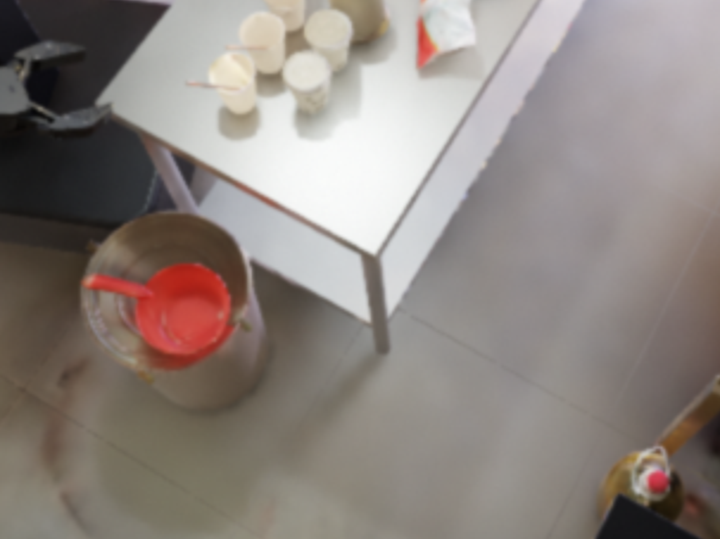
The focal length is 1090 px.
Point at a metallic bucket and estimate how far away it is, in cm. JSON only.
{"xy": [224, 383], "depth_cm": 233.3}
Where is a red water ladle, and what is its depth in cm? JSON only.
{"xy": [188, 302], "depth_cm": 215.7}
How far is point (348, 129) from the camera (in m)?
1.926
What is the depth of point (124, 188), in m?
2.377
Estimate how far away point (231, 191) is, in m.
2.527
